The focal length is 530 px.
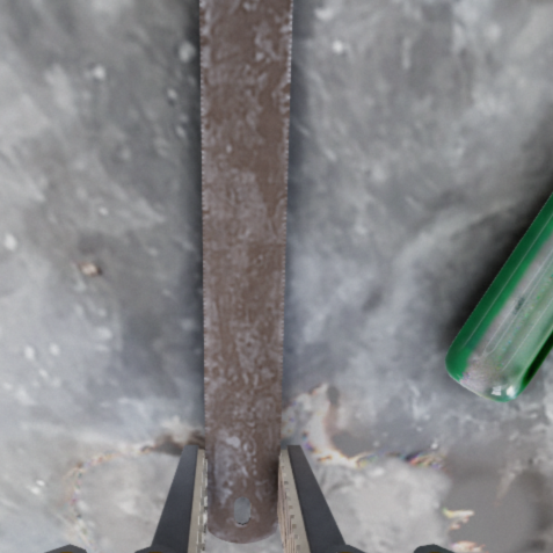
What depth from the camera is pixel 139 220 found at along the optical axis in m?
0.17

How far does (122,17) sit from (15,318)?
9.7cm

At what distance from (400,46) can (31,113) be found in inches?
4.33

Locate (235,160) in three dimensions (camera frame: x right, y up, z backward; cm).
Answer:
(-1.2, 3.2, -15.6)

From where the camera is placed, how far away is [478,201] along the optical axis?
0.18 meters

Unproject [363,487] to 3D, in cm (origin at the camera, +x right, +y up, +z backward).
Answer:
(3.2, -7.8, -19.2)

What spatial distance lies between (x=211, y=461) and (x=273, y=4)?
0.14 m

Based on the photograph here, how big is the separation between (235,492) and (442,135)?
0.13 metres

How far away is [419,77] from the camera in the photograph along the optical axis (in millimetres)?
169

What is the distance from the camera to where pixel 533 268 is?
161 mm

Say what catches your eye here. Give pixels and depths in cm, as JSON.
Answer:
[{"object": "flat metal bar", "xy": [242, 232], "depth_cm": 15.9}, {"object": "green screwdriver", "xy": [496, 353], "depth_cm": 16.1}]

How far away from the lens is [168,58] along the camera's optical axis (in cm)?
16.1

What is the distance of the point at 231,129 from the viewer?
0.507 feet

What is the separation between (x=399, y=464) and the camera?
0.627 ft

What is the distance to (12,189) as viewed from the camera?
16.2 cm
